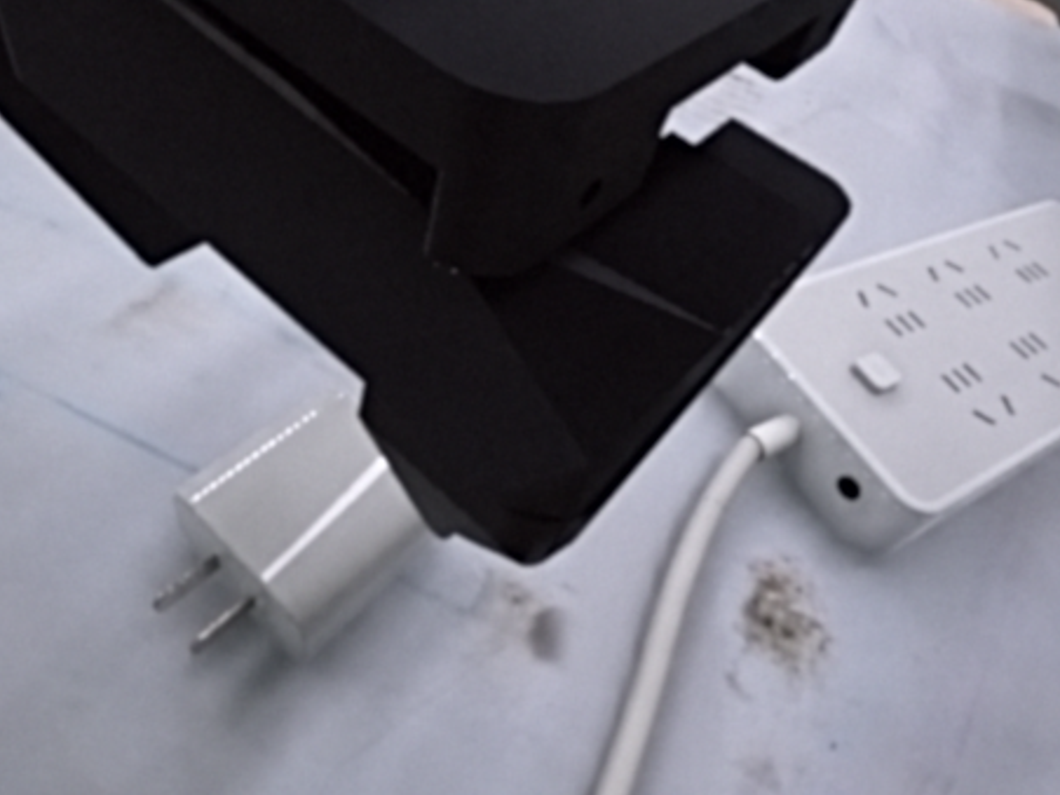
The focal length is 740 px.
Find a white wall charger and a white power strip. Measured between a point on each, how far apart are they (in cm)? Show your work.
White wall charger: pixel (308, 549), depth ≈ 16.4 cm
White power strip: pixel (1054, 324), depth ≈ 27.7 cm
Gap in the image plane ≈ 25.4 cm
Depth gap = 27.7 - 16.4 = 11.3 cm
Straight-line distance = sqrt(gap in the image plane^2 + depth gap^2) = sqrt(25.4^2 + 11.3^2) = 27.8 cm
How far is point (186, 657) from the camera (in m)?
0.171
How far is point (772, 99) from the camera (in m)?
0.412
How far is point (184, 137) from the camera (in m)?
0.061
